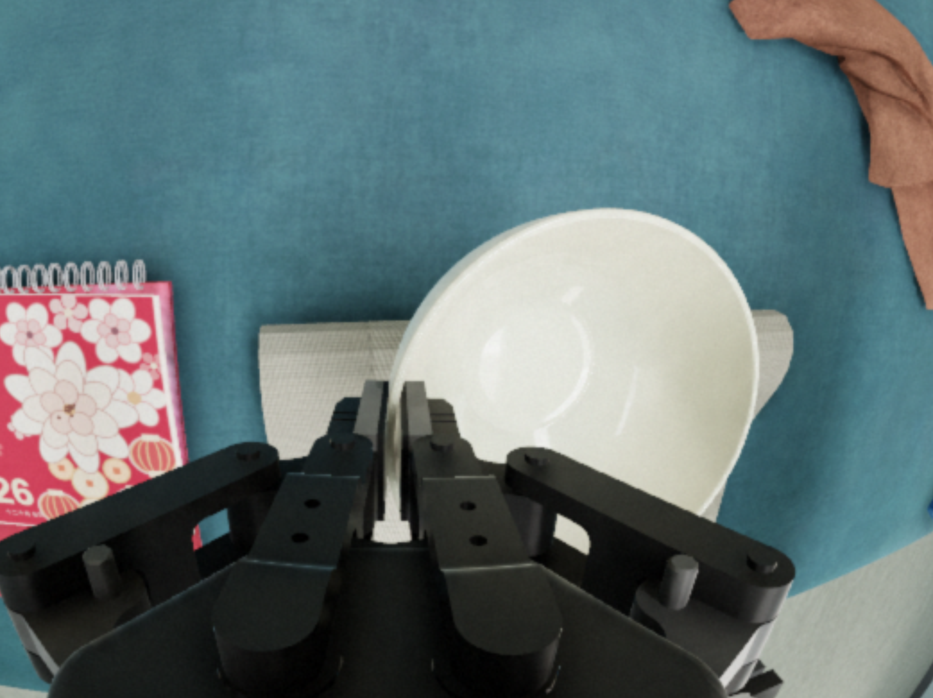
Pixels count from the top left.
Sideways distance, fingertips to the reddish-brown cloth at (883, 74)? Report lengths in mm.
Something like 325 mm to the right.

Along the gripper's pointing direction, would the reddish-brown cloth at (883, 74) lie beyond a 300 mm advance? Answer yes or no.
No

